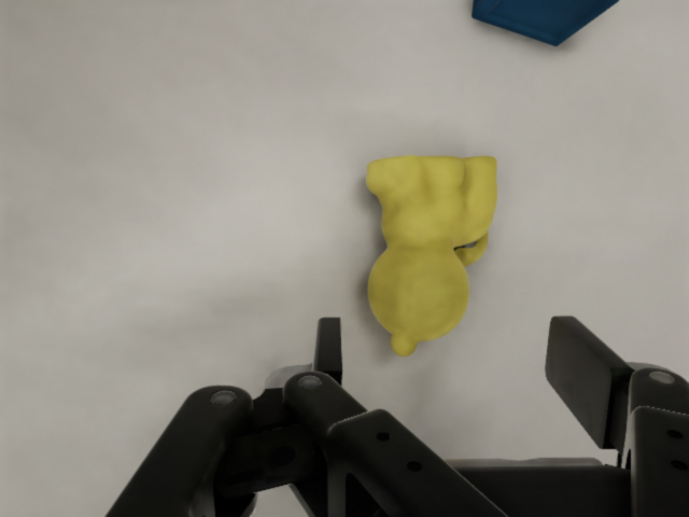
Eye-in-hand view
Operator: The yellow toy at (464, 199): less than 13 inches from camera? True or false?
Robot: True.
Operator: Give an estimate of the distance between the yellow toy at (464, 199) and the surface at (47, 19). Give it in inches.
Robot: It comes to 7.5 inches.
Operator: How far does the surface at (47, 19) lie from the point of view of this shot (inches)?
Robot: I'd say 8.7 inches.
Operator: Depth estimate for the surface at (454, 214), please. Give it in inches.
Robot: About 9.0 inches from the camera.
Operator: What distance is the surface at (678, 144) from the camera at (inches)?
Robot: It's roughly 12.3 inches from the lens.
